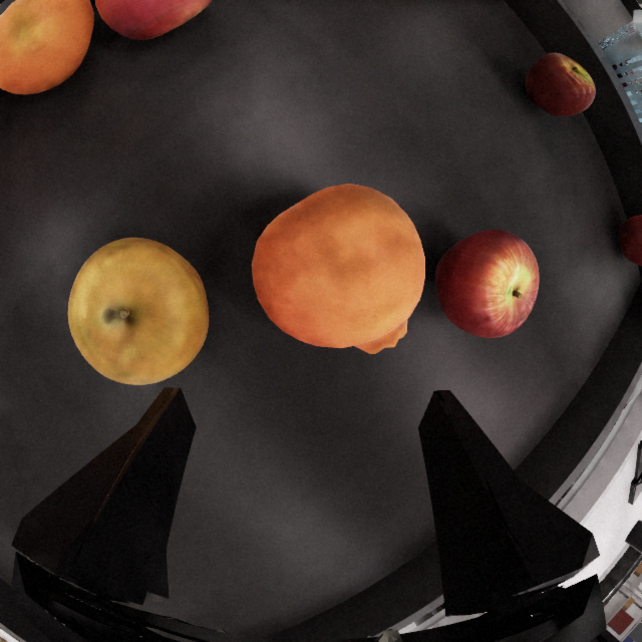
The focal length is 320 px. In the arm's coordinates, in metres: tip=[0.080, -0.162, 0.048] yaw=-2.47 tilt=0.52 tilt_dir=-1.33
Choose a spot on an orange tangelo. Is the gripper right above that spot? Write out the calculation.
Orange tangelo: at (332, 268)
Where the gripper would land: (272, 339)
Offset right in the image: about 0.019 m
Offset up in the image: about 0.048 m
Image right, in the arm's axes = (cos(yaw), sin(yaw)) = (cos(-2.47), sin(-2.47)) = (-0.783, -0.622)
Image up, in the arm's axes = (-sin(yaw), cos(yaw)) = (0.622, -0.783)
Move = offset right * image right + offset up * image up = 0.019 * (-0.783, -0.622) + 0.048 * (0.622, -0.783) = (0.015, -0.049) m
New position = tip + move = (0.080, -0.162) + (0.015, -0.049) = (0.095, -0.211) m
Length of the move = sqrt(0.015^2 + (-0.049)^2) = 0.051 m
Lined up (within 0.02 m)? 0.051 >= 0.02, so no
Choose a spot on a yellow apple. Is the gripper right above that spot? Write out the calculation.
Yellow apple: at (120, 322)
Where the gripper would land: (272, 339)
Offset right in the image: about -0.084 m
Offset up in the image: about 0.025 m
Image right, in the arm's axes = (cos(yaw), sin(yaw)) = (cos(-2.47), sin(-2.47)) = (-0.783, -0.622)
Image up, in the arm's axes = (-sin(yaw), cos(yaw)) = (0.622, -0.783)
Move = offset right * image right + offset up * image up = -0.084 * (-0.783, -0.622) + 0.025 * (0.622, -0.783) = (0.081, 0.033) m
New position = tip + move = (0.080, -0.162) + (0.081, 0.033) = (0.161, -0.129) m
Length of the move = sqrt(0.081^2 + 0.033^2) = 0.087 m
Lined up (within 0.02 m)? 0.087 >= 0.02, so no
